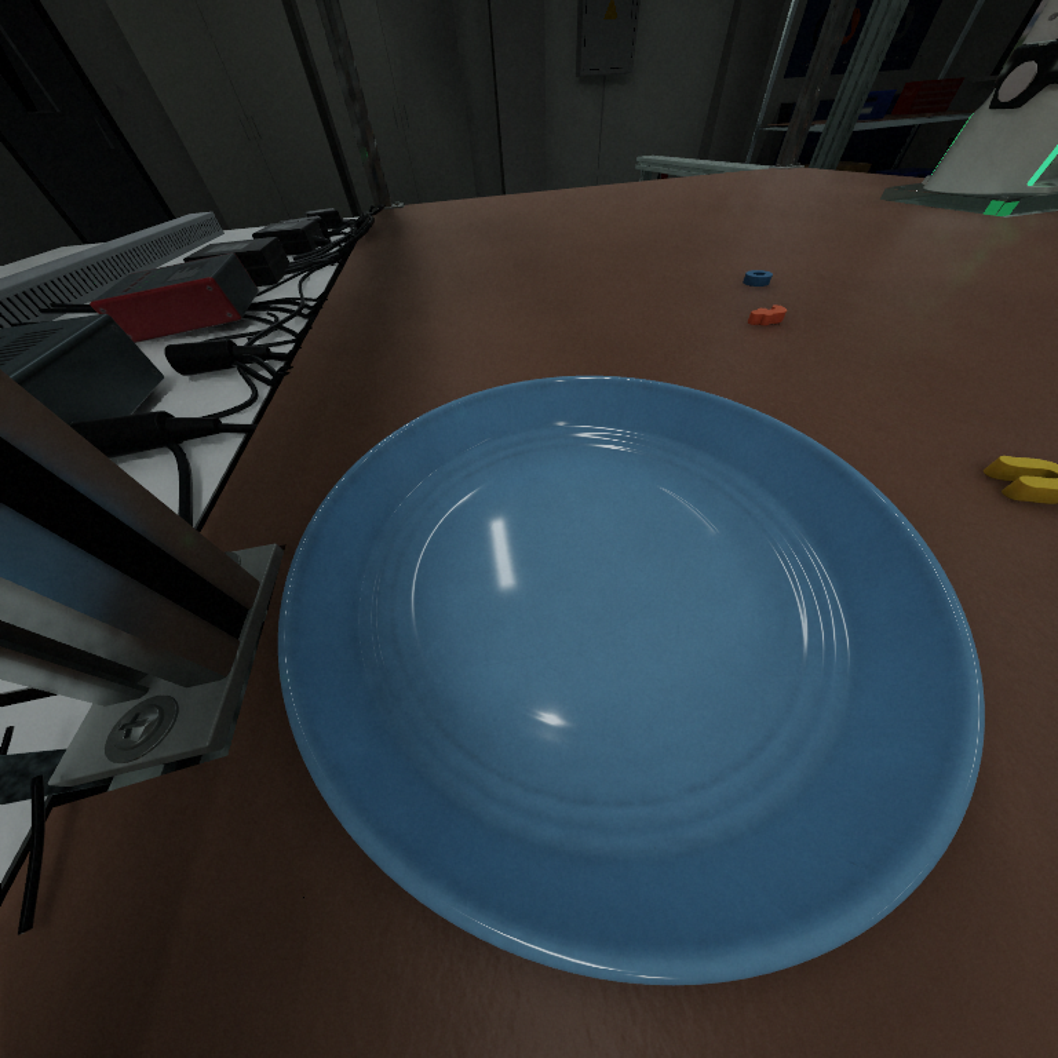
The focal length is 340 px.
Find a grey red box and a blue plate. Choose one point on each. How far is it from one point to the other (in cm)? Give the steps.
Grey red box: pixel (148, 316), depth ≈ 35.6 cm
Blue plate: pixel (784, 765), depth ≈ 9.0 cm
Offset across the image ≈ 54.0 cm
Depth offset = 35.6 - 9.0 = 26.6 cm
Distance = sqrt(offset across the image^2 + depth offset^2) = sqrt(54.0^2 + 26.6^2) = 60.2 cm
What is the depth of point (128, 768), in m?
0.10
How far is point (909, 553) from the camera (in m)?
0.10
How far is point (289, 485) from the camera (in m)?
0.19
